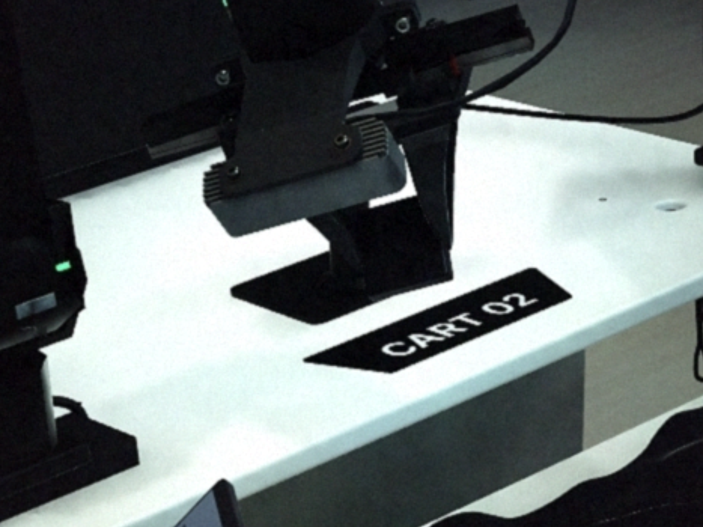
[INFO] depth to the point at x=444, y=48 (mm): 1017
[INFO] the point at x=113, y=163 z distance from camera (mm): 1751
[INFO] measured depth of the point at x=605, y=508 (mm): 1185
